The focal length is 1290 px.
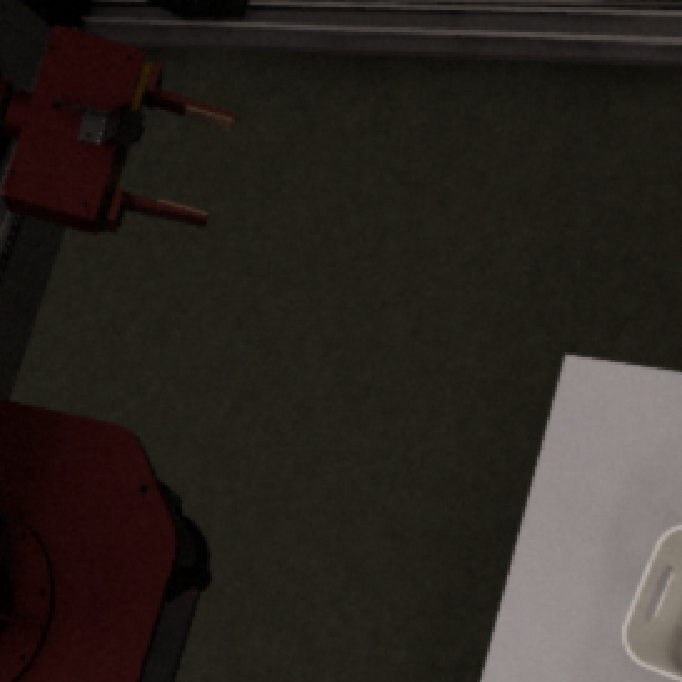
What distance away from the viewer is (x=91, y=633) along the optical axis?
63.32 inches

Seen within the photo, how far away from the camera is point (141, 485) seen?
164.7cm

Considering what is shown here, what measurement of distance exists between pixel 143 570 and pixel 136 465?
0.14m

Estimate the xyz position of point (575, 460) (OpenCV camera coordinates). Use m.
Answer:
(0.176, 0.091, 1.000)

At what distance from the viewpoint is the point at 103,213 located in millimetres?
979

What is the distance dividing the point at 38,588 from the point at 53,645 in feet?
0.26

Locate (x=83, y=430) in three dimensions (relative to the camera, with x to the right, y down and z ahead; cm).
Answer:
(-34.9, 12.2, 171.7)

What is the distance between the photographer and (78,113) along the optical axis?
97.2 cm

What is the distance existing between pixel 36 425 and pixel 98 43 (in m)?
0.88

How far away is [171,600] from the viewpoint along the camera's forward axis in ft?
5.59

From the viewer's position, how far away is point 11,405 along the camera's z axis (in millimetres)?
1789

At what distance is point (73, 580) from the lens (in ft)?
5.40

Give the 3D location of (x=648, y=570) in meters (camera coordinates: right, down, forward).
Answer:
(0.197, 0.149, 0.855)

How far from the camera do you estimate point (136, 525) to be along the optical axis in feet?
5.35

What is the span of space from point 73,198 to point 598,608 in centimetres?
49.1

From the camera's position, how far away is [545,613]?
0.97 metres
